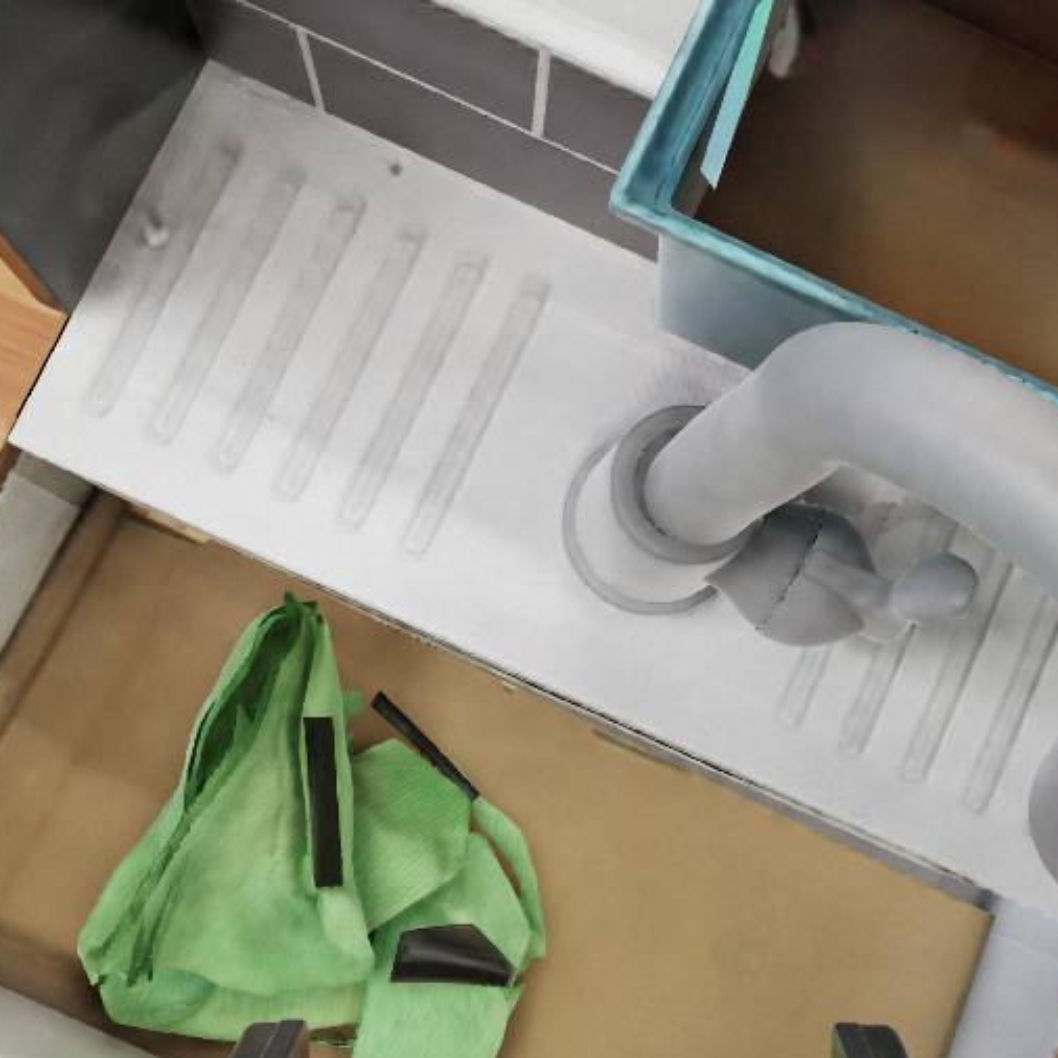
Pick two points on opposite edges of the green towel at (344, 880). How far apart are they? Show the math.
Real size ≈ 12.0 cm
Edge pixels: (177, 790), (520, 976)
Size in pixels = √((520 - 177)² + (976 - 790)²) = 390 px
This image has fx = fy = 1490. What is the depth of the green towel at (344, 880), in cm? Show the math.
Distance from the camera = focal length · real size / size in pixels = 1490 · 12.0 / 390 = 45.8 cm
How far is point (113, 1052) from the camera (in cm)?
43.6
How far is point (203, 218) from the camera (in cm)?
40.5
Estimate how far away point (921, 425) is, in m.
0.195
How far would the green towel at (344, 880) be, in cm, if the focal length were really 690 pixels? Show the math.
Distance from the camera = focal length · real size / size in pixels = 690 · 12.0 / 390 = 21.2 cm
